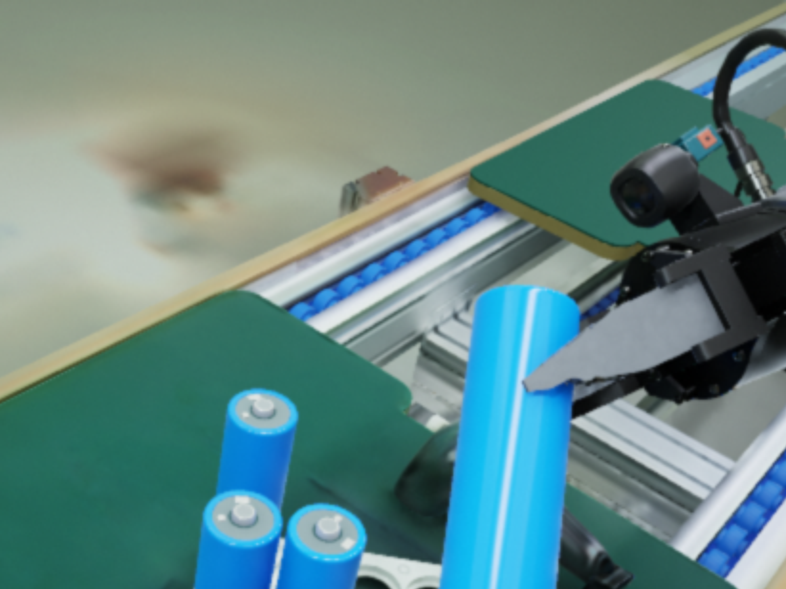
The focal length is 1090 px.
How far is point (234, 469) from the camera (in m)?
0.617
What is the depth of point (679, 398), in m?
0.445
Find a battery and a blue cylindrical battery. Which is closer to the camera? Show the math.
Battery: pixel (230, 561), depth: about 53.5 cm
Blue cylindrical battery: pixel (276, 415), depth: about 60.9 cm
Comparison: 53.5 < 60.9
Closer to the camera: battery
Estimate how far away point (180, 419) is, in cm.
82.1
